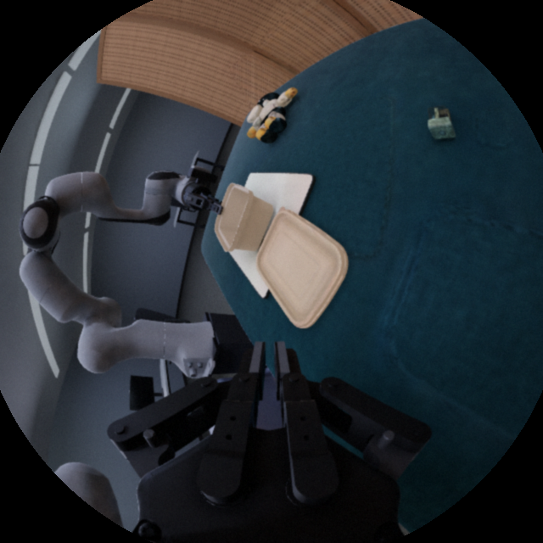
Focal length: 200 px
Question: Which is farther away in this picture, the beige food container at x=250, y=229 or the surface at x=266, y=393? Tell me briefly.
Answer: the surface at x=266, y=393

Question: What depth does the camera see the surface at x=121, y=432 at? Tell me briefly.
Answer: Depth: 0.044 m.

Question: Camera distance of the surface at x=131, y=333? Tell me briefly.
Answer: Looks like 0.422 m.

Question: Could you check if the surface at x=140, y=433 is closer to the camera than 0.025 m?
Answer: no

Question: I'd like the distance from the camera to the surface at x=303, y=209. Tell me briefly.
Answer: Its depth is about 0.297 m.

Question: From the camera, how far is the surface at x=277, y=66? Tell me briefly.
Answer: Somewhere near 0.658 m.

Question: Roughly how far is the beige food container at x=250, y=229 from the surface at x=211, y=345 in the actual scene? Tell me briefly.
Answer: Best guess: 0.356 m.

